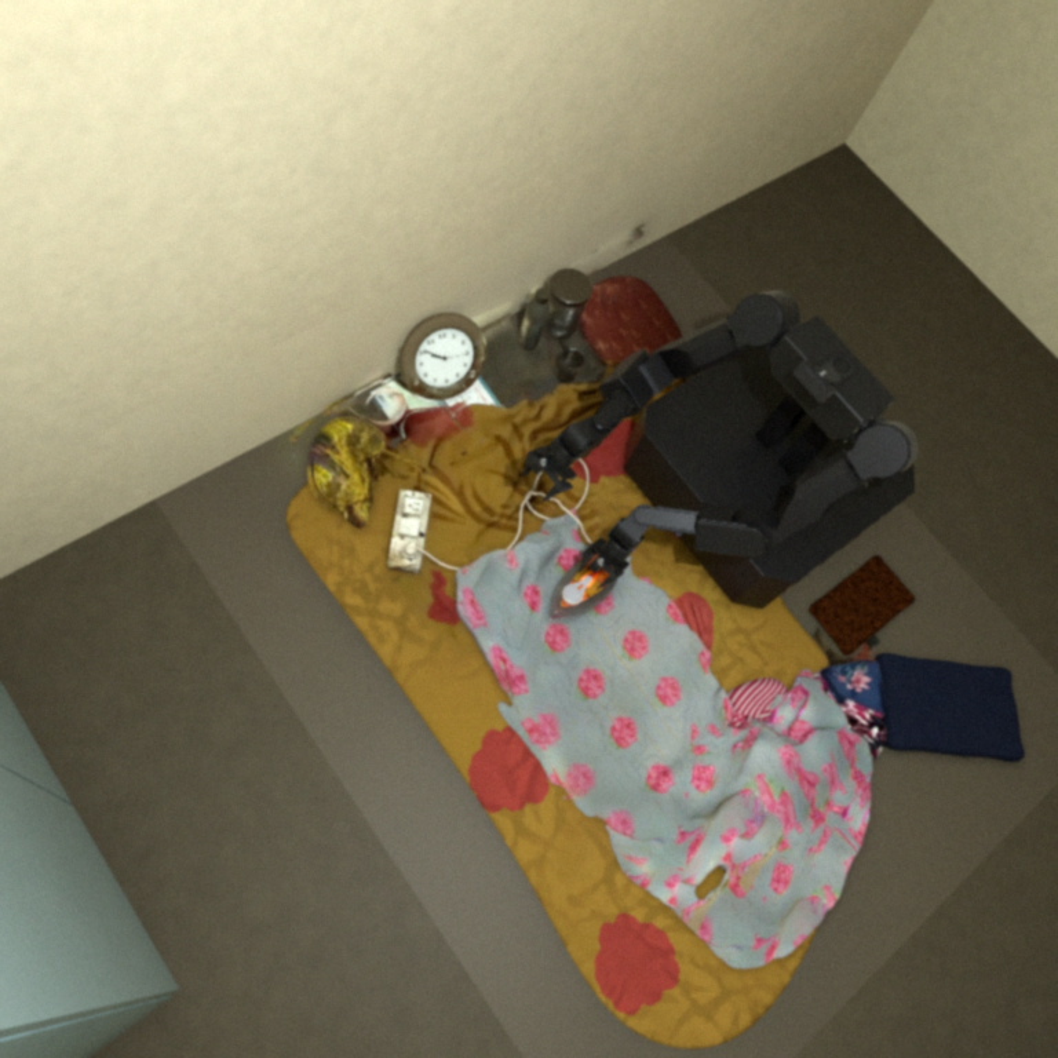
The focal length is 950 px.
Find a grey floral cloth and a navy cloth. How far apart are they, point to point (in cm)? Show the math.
Grey floral cloth: at (639, 754), depth ≈ 238.2 cm
Navy cloth: at (915, 703), depth ≈ 254.8 cm
Difference in the image plane ≈ 76.8 cm
Depth difference = 254.8 - 238.2 = 16.6 cm
Straight-line distance = √(difference in the image plane² + depth difference²) = √(76.8² + 16.6²) = 78.6 cm
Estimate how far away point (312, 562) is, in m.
2.433
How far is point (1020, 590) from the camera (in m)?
2.800
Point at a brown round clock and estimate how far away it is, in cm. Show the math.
Pixel: (449, 340)
Edges: (410, 389), (475, 323)
Apparent span = √((475 - 410)² + (389 - 323)²) = 93 px
Physical span ≈ 25.4 cm
Depth = focal length × physical span / apparent span = 950 × 25.4 / 93 = 259.5 cm
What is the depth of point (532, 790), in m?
2.300
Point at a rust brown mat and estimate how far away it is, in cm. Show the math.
Pixel: (854, 619)
Edges: (841, 580), (881, 628)
Apparent span = √((881 - 841)² + (628 - 580)²) = 62 px
Physical span ≈ 16.9 cm
Depth = focal length × physical span / apparent span = 950 × 16.9 / 62 = 259.0 cm
